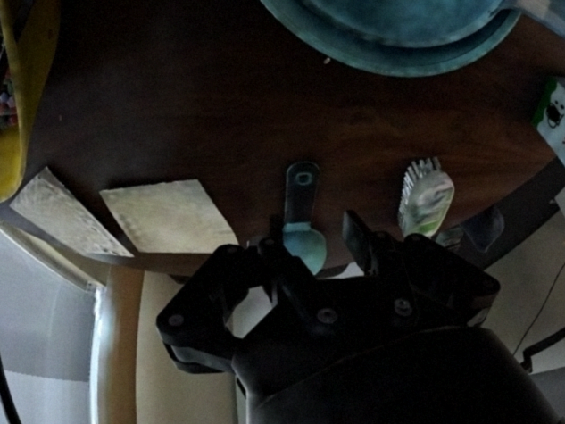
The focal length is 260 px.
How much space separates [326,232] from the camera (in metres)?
0.26

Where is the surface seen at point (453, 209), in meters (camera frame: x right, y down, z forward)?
(0.190, -0.003, 0.240)

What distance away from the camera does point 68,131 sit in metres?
0.12

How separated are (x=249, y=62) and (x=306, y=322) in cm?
11.6

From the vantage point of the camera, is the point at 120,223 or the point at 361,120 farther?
the point at 120,223

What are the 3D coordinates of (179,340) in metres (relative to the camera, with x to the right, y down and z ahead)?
(-0.033, 0.042, 0.071)

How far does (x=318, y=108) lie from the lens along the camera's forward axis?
0.446 ft

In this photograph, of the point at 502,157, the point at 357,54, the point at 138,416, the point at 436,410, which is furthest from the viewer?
the point at 138,416

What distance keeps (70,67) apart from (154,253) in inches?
8.86

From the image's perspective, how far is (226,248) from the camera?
0.12 m

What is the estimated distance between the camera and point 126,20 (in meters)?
0.08

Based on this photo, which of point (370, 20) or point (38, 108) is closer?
point (370, 20)

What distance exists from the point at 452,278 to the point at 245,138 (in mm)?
136

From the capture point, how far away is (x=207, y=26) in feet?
0.30

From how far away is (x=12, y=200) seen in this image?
164 millimetres

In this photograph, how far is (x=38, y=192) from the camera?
158mm
